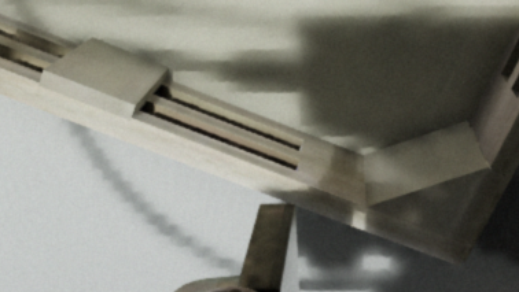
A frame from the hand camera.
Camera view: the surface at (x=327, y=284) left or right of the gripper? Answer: left
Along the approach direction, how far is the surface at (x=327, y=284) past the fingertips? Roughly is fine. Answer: 13 cm
